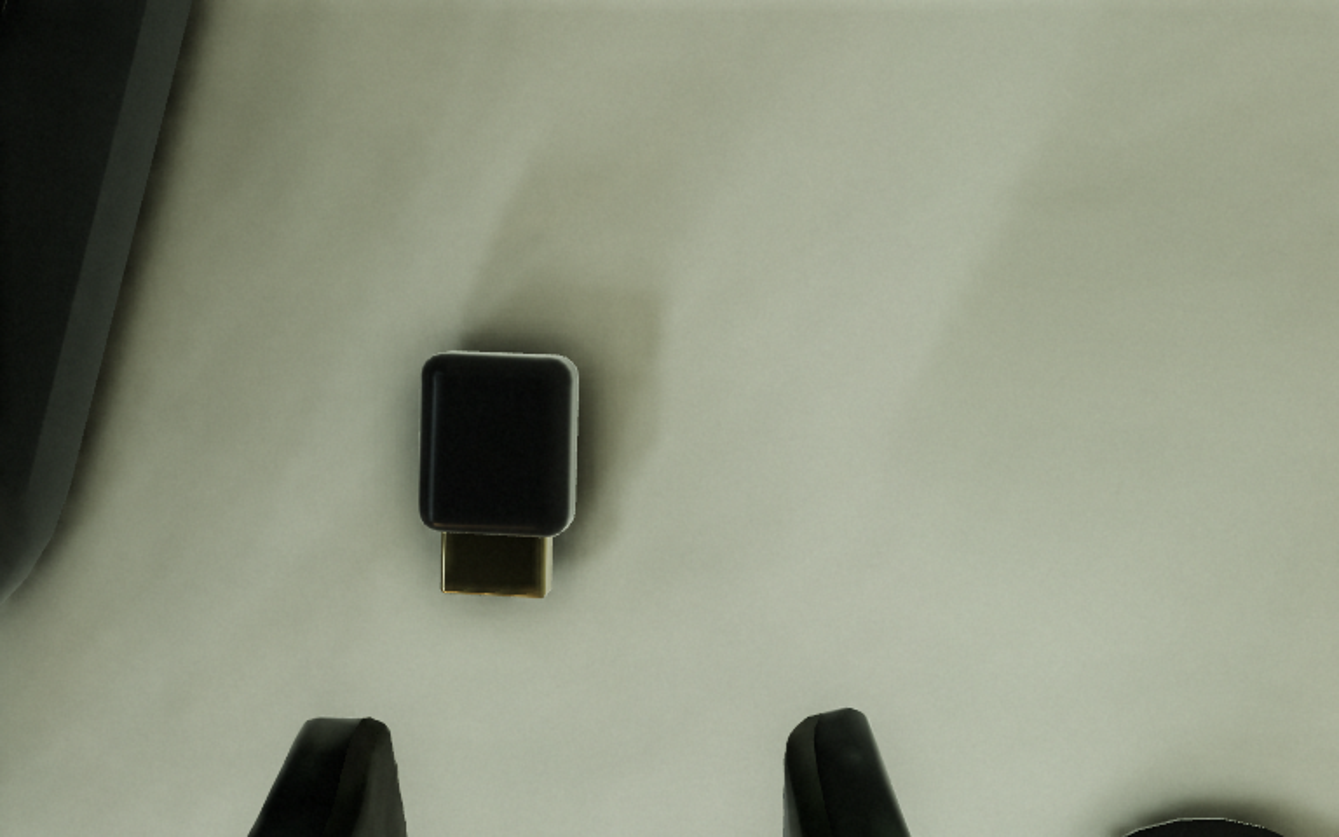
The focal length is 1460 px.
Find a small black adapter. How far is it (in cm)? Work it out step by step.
Position in the image: (511, 457)
Opposite edges: (494, 596), (500, 352)
Size in the image = √((500 - 494)² + (596 - 352)²) = 244 px
Physical size ≈ 2.7 cm
Depth = focal length · physical size / size in the image = 1460 · 2.7 / 244 = 16.2 cm
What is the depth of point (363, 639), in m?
0.172
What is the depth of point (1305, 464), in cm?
15.8
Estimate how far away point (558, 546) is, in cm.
16.9
